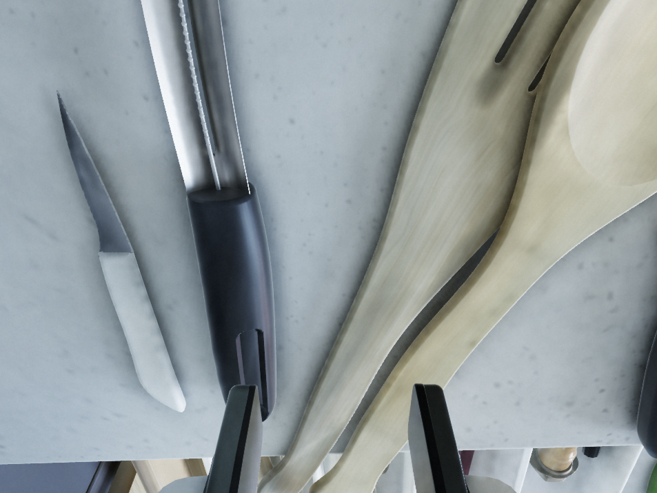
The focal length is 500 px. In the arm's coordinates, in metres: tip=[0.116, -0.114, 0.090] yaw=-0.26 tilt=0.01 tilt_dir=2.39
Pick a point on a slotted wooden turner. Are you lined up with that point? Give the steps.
Slotted wooden turner: pixel (471, 136)
Going straight down, the gripper lands at: (337, 260)
Error right in the image ≈ 0.043 m
Error up in the image ≈ 0.052 m
Image right, in the arm's axes = (cos(yaw), sin(yaw)) = (cos(-0.26), sin(-0.26)) = (0.966, -0.257)
Image up, in the arm's axes = (-sin(yaw), cos(yaw)) = (0.257, 0.966)
Move = error right × image right + error up × image up = 0.043 × (0.966, -0.257) + 0.052 × (0.257, 0.966) = (0.055, 0.039) m
New position = tip + move = (0.116, -0.114) + (0.055, 0.039) = (0.171, -0.075) m
Length of the move = √(0.055² + 0.039²) = 0.067 m
Lined up (within 0.02 m)? 0.067 ≥ 0.02, so no
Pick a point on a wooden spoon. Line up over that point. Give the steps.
Wooden spoon: pixel (590, 90)
Going straight down, the gripper lands at: (337, 260)
Error right in the image ≈ 0.074 m
Error up in the image ≈ 0.068 m
Image right, in the arm's axes = (cos(yaw), sin(yaw)) = (cos(-0.26), sin(-0.26)) = (0.966, -0.257)
Image up, in the arm's axes = (-sin(yaw), cos(yaw)) = (0.257, 0.966)
Move = error right × image right + error up × image up = 0.074 × (0.966, -0.257) + 0.068 × (0.257, 0.966) = (0.089, 0.047) m
New position = tip + move = (0.116, -0.114) + (0.089, 0.047) = (0.205, -0.067) m
Length of the move = √(0.089² + 0.047²) = 0.101 m
Lined up already (within 0.02 m)? 0.101 ≥ 0.02, so no
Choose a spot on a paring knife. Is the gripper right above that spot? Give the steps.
Paring knife: pixel (118, 281)
Going straight down, the gripper lands at: (337, 260)
Error right in the image ≈ -0.086 m
Error up in the image ≈ -0.006 m
Image right, in the arm's axes = (cos(yaw), sin(yaw)) = (cos(-0.26), sin(-0.26)) = (0.966, -0.257)
Image up, in the arm's axes = (-sin(yaw), cos(yaw)) = (0.257, 0.966)
Move = error right × image right + error up × image up = -0.086 × (0.966, -0.257) + (-0.006) × (0.257, 0.966) = (-0.085, 0.016) m
New position = tip + move = (0.116, -0.114) + (-0.085, 0.016) = (0.031, -0.098) m
Length of the move = √((-0.085)² + 0.016²) = 0.086 m
Lined up (within 0.02 m)? 0.086 ≥ 0.02, so no
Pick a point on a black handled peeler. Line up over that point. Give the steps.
Black handled peeler: pixel (225, 219)
Going straight down, the gripper lands at: (337, 260)
Error right in the image ≈ -0.036 m
Error up in the image ≈ 0.030 m
Image right, in the arm's axes = (cos(yaw), sin(yaw)) = (cos(-0.26), sin(-0.26)) = (0.966, -0.257)
Image up, in the arm's axes = (-sin(yaw), cos(yaw)) = (0.257, 0.966)
Move = error right × image right + error up × image up = -0.036 × (0.966, -0.257) + 0.030 × (0.257, 0.966) = (-0.027, 0.038) m
New position = tip + move = (0.116, -0.114) + (-0.027, 0.038) = (0.089, -0.076) m
Length of the move = √((-0.027)² + 0.038²) = 0.047 m
Lined up already (within 0.02 m)? 0.047 ≥ 0.02, so no
